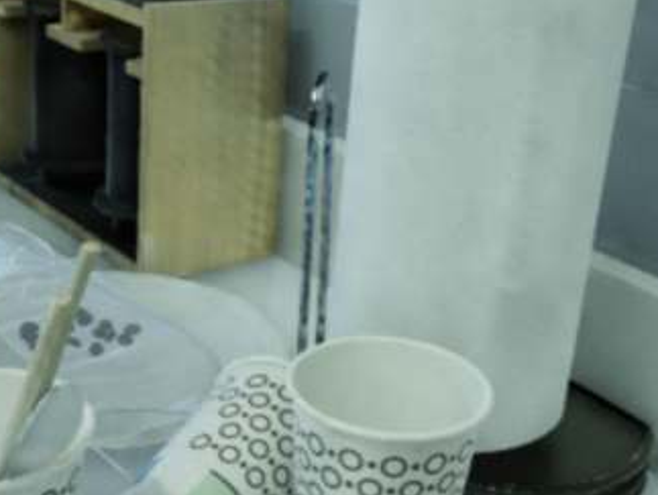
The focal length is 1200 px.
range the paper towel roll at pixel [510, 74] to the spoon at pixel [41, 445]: 25.6 cm
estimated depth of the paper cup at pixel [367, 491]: 49.2 cm
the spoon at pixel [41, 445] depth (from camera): 43.0 cm
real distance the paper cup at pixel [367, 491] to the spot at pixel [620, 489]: 19.8 cm
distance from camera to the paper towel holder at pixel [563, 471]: 62.8 cm
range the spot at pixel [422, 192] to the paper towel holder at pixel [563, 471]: 17.6 cm
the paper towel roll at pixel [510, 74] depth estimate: 53.2 cm
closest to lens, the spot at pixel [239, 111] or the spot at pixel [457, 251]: the spot at pixel [457, 251]
